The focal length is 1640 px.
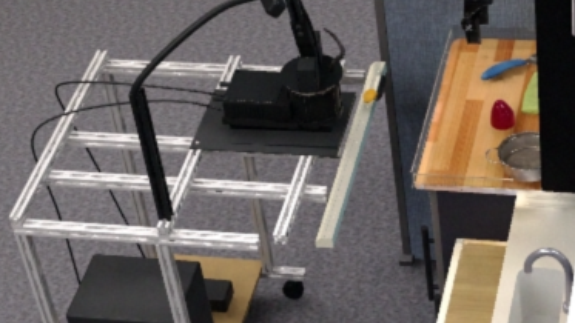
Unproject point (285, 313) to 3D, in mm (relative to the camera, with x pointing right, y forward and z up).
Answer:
(-3, 3307, -306)

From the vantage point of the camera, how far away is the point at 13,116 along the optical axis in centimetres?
393.6

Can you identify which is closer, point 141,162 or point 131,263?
point 131,263

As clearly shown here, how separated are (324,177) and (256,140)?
2.817 feet

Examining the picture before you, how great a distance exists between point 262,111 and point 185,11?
1.470 metres

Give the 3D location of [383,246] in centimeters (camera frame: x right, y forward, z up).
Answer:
(19.9, 341.9, -17.8)

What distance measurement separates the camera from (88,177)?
9.158 feet

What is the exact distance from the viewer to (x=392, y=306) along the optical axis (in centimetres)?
328.1

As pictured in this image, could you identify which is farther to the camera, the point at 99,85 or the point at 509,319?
the point at 99,85

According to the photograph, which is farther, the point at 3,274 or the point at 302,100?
the point at 3,274

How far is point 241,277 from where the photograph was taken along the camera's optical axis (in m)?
3.276

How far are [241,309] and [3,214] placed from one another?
72.5 cm

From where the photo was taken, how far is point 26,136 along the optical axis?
12.692 feet

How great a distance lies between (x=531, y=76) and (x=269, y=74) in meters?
0.450

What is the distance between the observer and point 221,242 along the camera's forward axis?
262.9 centimetres

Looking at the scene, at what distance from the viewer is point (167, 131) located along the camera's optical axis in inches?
150.13

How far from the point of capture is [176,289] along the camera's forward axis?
272.9 centimetres
